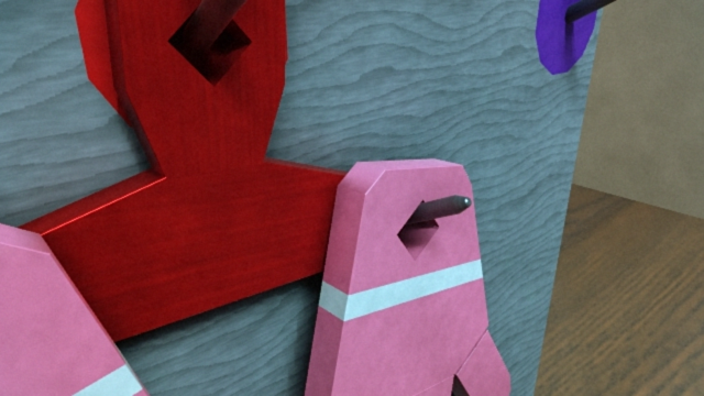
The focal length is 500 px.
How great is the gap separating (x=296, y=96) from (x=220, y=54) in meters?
0.022

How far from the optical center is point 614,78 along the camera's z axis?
0.657 m

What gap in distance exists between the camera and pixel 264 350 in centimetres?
14.2

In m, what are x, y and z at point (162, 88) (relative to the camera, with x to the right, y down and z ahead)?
(-0.036, -0.021, 0.094)

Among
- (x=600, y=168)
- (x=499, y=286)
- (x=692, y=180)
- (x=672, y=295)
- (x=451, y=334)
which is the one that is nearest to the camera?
(x=451, y=334)

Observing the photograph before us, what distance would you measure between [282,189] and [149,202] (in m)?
0.031

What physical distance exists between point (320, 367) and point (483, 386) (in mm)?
80

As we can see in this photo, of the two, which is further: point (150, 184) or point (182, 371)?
point (182, 371)

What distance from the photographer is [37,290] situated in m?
0.080

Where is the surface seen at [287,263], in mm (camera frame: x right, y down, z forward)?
(-16, 17, 127)

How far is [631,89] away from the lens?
2.116 ft

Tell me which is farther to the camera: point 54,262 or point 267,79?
point 267,79

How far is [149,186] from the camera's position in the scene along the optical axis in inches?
3.87

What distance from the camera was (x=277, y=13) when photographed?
0.344 feet

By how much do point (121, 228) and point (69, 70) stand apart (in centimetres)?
3.0

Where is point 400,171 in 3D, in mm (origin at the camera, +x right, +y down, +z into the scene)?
(13, -7, 128)

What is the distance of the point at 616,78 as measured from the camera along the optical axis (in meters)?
0.655

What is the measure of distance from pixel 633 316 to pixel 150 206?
45.7 centimetres

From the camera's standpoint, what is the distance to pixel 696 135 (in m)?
0.605

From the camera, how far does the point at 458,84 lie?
0.162m

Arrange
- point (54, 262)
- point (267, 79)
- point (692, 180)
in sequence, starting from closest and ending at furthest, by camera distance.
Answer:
point (54, 262) < point (267, 79) < point (692, 180)

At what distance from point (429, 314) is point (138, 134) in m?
0.097

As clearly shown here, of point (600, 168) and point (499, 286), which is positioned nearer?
point (499, 286)
